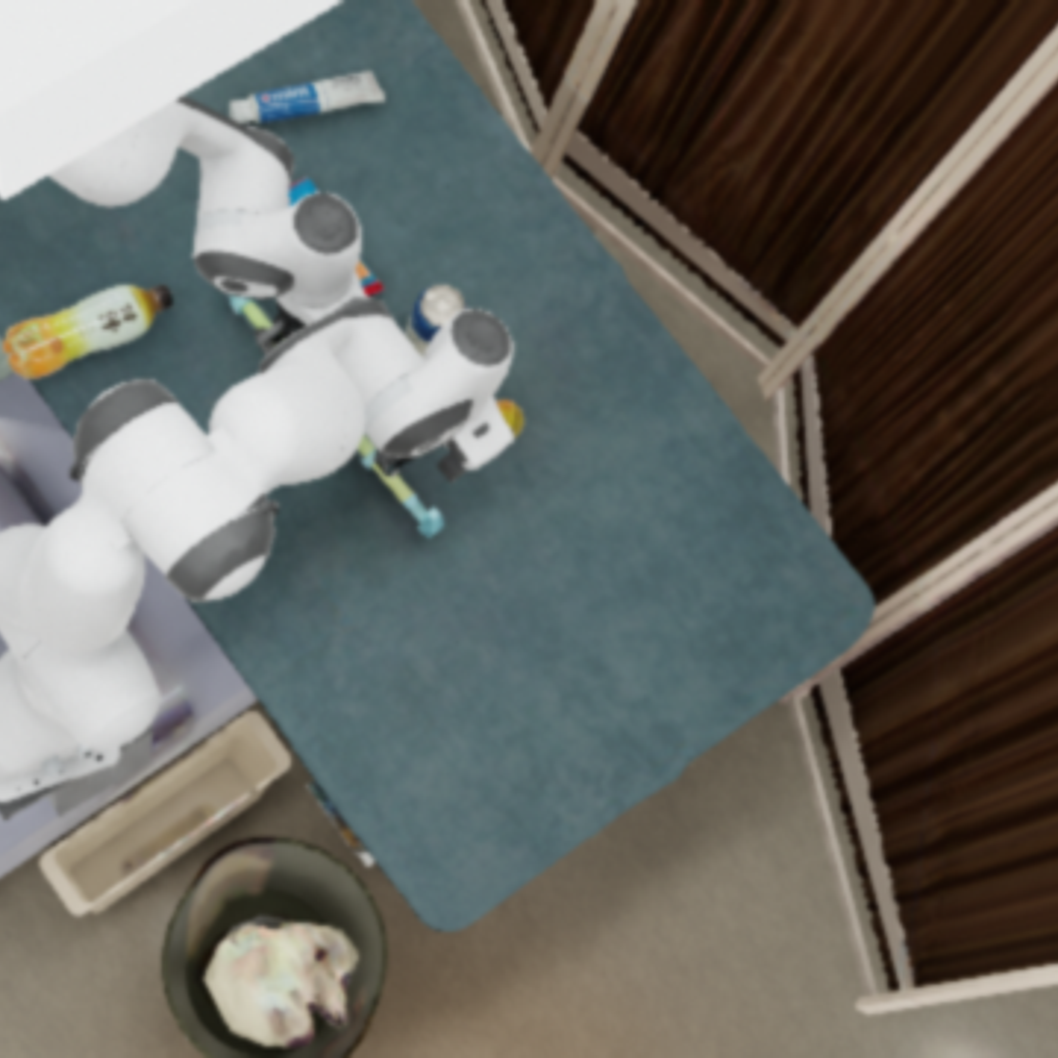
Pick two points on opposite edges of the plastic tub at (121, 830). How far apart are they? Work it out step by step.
Physical size ≈ 37.6 cm
Edge pixels: (57, 893), (278, 737)
Size in pixels = √((278 − 57)² + (893 − 737)²) = 271 px
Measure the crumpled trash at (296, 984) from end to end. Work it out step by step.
Physical size ≈ 19.8 cm
Edge pixels: (205, 975), (346, 990)
Size in pixels = √((346 − 205)² + (990 − 975)²) = 142 px
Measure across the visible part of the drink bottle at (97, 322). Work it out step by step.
Physical size ≈ 20.0 cm
Edge pixels: (9, 358), (158, 299)
Size in pixels = √((158 − 9)² + (358 − 299)²) = 160 px
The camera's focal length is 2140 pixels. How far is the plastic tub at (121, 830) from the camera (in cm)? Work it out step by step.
Distance from the camera = focal length × physical size / size in pixels = 2140 × 37.6 / 271 = 296.9 cm
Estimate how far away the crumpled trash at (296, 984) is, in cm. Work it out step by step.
Distance from the camera = focal length × physical size / size in pixels = 2140 × 19.8 / 142 = 298.4 cm
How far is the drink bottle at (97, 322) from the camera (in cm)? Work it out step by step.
Distance from the camera = focal length × physical size / size in pixels = 2140 × 20.0 / 160 = 267.5 cm
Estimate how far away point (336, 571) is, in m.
2.64
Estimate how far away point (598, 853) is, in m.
3.30
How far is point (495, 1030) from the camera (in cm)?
321.5
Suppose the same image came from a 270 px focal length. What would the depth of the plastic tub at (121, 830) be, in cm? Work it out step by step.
Distance from the camera = focal length × physical size / size in pixels = 270 × 37.6 / 271 = 37.5 cm
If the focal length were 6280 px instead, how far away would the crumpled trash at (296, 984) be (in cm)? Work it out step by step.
Distance from the camera = focal length × physical size / size in pixels = 6280 × 19.8 / 142 = 875.7 cm
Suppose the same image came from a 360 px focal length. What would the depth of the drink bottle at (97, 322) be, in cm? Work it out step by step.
Distance from the camera = focal length × physical size / size in pixels = 360 × 20.0 / 160 = 45.0 cm
